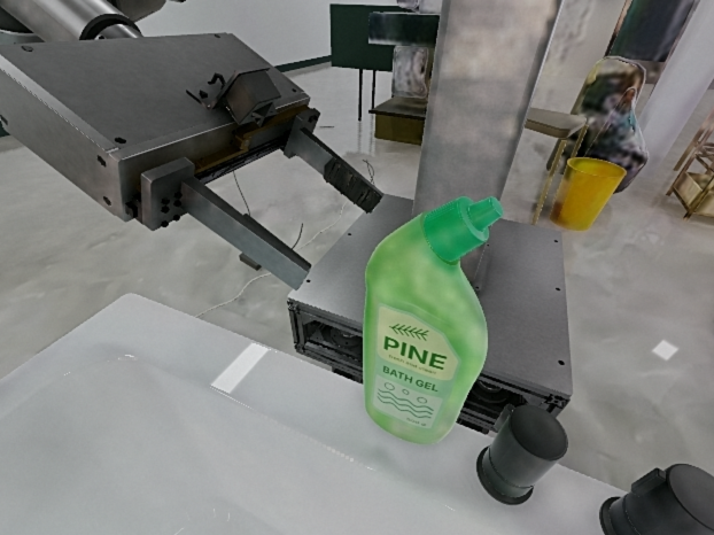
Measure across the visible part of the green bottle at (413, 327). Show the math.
Actual size ≈ 9.0 cm
Endpoints: (362, 327), (486, 327)
Size in pixels = 486 - 362 = 124 px
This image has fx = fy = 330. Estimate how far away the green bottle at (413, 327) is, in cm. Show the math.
Distance from the camera = focal length * actual size / size in pixels = 330 * 9.0 / 124 = 24.0 cm
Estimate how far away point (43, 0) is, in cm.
19.7
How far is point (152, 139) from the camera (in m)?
0.17
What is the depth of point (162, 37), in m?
0.22
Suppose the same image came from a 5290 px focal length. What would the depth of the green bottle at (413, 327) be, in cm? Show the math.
Distance from the camera = focal length * actual size / size in pixels = 5290 * 9.0 / 124 = 384.0 cm
